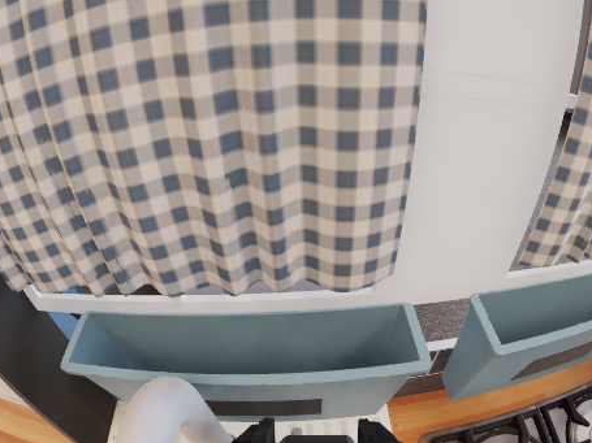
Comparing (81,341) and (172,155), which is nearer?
(172,155)

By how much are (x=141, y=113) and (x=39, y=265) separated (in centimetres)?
13.2

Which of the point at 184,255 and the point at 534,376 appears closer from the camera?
the point at 184,255

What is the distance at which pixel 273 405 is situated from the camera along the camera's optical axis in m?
0.229

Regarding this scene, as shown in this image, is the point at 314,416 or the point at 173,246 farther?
the point at 314,416

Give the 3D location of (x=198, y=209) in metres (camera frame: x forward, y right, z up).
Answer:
(0.159, -0.048, 0.006)

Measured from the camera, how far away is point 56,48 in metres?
0.106

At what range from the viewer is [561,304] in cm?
24.0

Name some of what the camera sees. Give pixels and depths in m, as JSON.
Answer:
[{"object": "tap spout", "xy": [164, 399], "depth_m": 0.133}]

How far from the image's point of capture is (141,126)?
13.0 centimetres

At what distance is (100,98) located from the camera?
0.384 feet

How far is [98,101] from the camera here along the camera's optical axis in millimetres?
118

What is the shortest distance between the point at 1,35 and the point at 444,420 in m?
0.469

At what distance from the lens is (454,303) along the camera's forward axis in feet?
3.510

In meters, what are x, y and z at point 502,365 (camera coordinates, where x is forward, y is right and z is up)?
(0.211, 0.161, -0.114)

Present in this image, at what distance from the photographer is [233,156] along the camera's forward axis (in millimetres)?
143

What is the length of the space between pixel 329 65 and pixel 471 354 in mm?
234

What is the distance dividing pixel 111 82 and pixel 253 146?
2.63 inches
